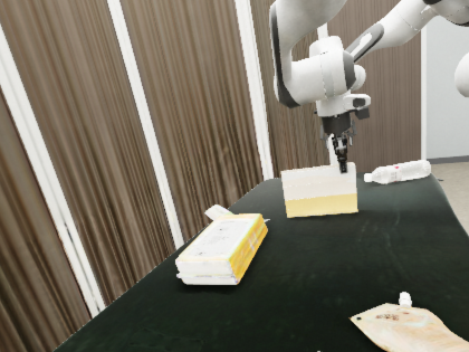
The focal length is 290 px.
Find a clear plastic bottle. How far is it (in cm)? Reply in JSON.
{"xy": [380, 173], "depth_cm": 104.4}
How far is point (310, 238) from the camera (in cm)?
75.1
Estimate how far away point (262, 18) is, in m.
1.350
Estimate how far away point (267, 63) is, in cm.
139.6
